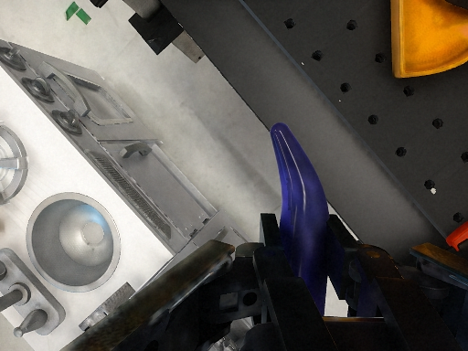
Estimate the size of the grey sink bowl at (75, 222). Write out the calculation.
True size ≈ 16.3 cm
Edges: (37, 206), (109, 278)
Size in pixels = sqrt((109 - 37)^2 + (278 - 206)^2) = 102 px
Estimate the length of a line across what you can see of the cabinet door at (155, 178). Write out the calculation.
True size ≈ 21.7 cm
Edges: (125, 146), (200, 228)
Size in pixels = sqrt((200 - 125)^2 + (228 - 146)^2) = 111 px
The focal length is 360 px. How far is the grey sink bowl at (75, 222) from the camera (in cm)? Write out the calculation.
Distance from the camera = focal length * true size / size in pixels = 360 * 16.3 / 102 = 57.5 cm
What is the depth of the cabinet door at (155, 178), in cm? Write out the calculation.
Distance from the camera = focal length * true size / size in pixels = 360 * 21.7 / 111 = 70.4 cm
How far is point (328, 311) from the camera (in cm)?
96.8
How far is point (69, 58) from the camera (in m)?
1.009
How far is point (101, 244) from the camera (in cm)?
62.2
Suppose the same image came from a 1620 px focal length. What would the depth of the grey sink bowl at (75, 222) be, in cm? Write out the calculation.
Distance from the camera = focal length * true size / size in pixels = 1620 * 16.3 / 102 = 258.9 cm
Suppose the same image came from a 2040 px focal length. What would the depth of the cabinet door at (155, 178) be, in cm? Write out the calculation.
Distance from the camera = focal length * true size / size in pixels = 2040 * 21.7 / 111 = 398.8 cm
